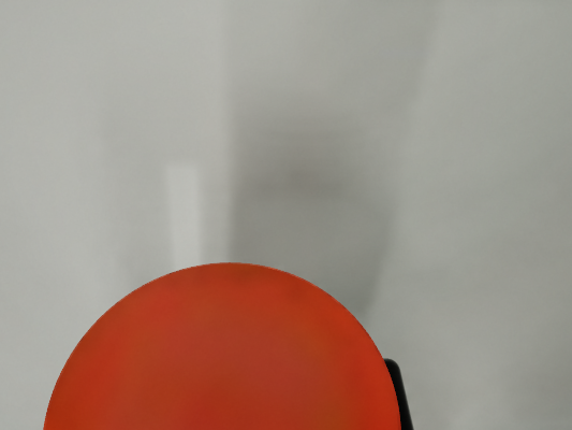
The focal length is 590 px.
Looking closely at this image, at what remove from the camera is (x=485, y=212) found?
0.551 feet

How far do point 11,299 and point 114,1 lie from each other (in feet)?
0.365

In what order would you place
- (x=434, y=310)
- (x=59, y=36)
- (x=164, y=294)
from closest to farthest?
(x=164, y=294)
(x=59, y=36)
(x=434, y=310)

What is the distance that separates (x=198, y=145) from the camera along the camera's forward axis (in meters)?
0.154

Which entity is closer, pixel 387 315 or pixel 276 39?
pixel 276 39

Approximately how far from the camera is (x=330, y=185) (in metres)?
0.162

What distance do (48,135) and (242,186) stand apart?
2.05 inches

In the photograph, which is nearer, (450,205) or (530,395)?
(450,205)

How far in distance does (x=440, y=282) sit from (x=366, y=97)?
0.071 metres

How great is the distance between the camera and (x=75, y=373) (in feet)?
0.254

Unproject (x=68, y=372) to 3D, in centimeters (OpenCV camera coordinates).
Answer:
(-2.9, 2.1, 7.7)

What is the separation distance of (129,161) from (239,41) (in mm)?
46

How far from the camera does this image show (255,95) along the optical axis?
0.474 ft

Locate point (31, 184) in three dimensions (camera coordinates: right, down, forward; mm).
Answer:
(-70, -8, 162)

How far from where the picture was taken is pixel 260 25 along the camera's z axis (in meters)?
0.133

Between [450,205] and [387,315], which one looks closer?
[450,205]

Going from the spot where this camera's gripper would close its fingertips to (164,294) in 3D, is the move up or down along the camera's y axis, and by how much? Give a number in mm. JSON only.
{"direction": "up", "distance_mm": 20}

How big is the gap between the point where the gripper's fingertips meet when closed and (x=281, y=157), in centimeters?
6.8

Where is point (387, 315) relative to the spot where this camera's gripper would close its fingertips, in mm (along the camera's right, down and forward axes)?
(43, 2, 89)

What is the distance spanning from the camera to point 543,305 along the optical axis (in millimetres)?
193

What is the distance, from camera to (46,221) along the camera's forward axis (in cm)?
17.1

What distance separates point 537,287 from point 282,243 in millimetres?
83

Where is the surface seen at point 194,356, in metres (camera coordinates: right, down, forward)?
(-0.012, 0.019, 0.079)

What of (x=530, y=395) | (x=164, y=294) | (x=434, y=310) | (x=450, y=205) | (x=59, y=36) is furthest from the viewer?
(x=530, y=395)

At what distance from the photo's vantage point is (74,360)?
7.8cm

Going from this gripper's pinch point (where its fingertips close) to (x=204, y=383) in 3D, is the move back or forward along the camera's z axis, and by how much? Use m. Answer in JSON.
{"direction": "back", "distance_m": 0.031}

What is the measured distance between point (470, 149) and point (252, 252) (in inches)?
2.72
